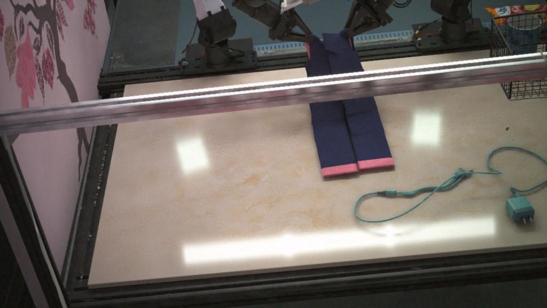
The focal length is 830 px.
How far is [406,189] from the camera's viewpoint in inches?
67.21

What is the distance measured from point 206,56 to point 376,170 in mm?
605

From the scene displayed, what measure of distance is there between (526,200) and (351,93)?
531 mm

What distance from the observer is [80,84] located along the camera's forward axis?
6.433 ft

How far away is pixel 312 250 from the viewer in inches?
62.65

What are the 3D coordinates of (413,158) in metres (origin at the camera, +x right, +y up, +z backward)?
(0.302, -0.010, -1.785)

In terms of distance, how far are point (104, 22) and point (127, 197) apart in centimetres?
71.9

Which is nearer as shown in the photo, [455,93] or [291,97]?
[291,97]

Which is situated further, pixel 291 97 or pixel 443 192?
pixel 443 192

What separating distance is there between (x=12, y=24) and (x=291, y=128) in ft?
2.24

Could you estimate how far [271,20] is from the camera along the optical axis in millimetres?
1885

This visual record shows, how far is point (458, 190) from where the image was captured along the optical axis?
5.549 ft

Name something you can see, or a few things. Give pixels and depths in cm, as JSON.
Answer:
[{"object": "black wire basket", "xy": [509, 50], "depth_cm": 132.0}, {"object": "teal charging cable", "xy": [388, 192], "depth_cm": 169.3}, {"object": "navy blue folded fabric", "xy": [343, 124], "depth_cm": 188.7}]

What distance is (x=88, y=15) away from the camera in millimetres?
2111

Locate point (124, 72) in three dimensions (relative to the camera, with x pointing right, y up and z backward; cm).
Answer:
(-39.2, 21.4, -217.1)

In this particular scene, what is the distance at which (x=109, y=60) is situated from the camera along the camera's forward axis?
2.22m

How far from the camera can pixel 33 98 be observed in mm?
1584

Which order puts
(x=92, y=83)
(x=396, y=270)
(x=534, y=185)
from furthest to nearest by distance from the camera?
1. (x=92, y=83)
2. (x=534, y=185)
3. (x=396, y=270)
